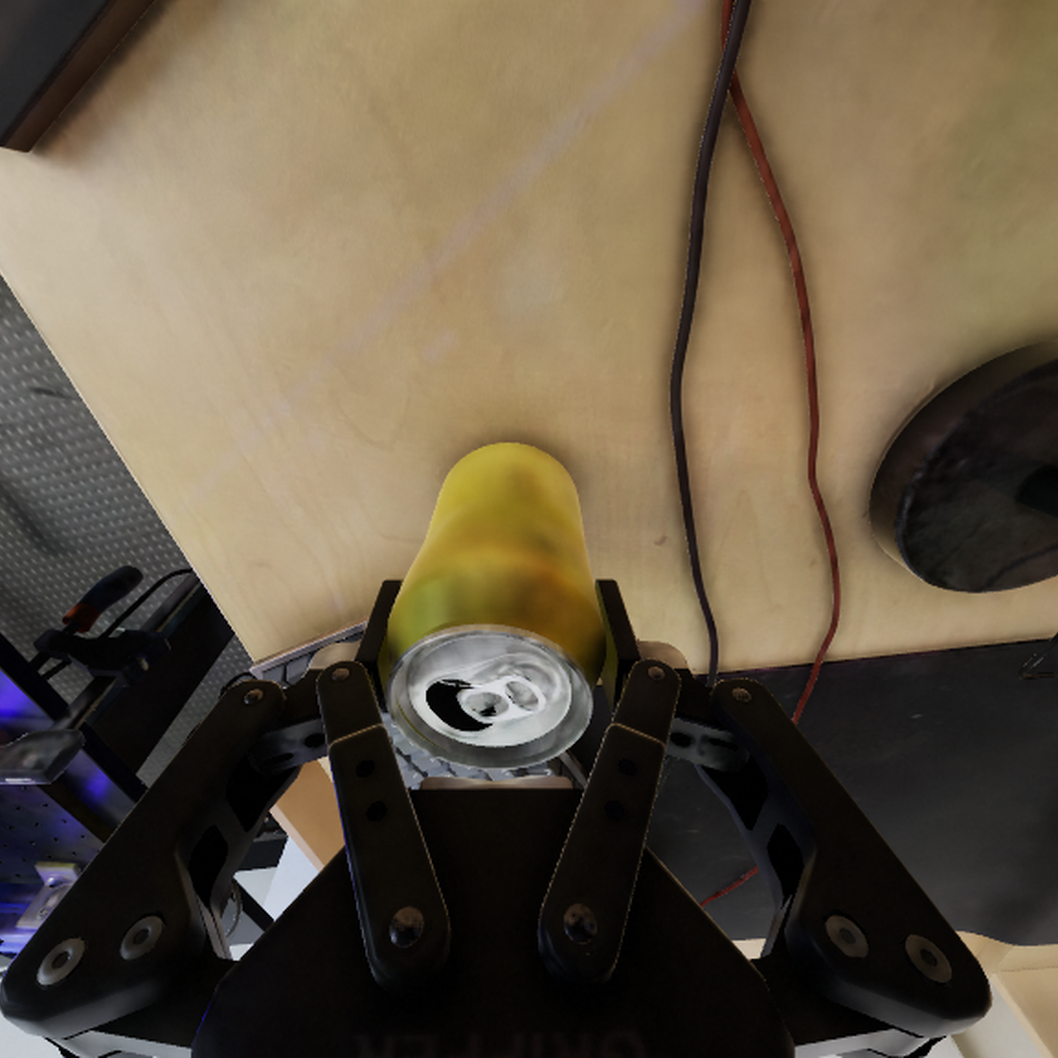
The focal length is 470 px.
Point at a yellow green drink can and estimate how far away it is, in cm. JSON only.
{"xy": [474, 612], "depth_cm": 11.5}
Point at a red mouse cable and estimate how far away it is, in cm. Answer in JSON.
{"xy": [807, 333], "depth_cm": 19.0}
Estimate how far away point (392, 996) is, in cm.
6.6
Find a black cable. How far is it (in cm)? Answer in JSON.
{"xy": [726, 68], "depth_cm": 14.9}
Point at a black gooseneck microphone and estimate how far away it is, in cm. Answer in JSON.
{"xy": [994, 498], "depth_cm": 20.9}
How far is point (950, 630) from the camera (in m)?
0.278
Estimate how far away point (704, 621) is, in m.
0.274
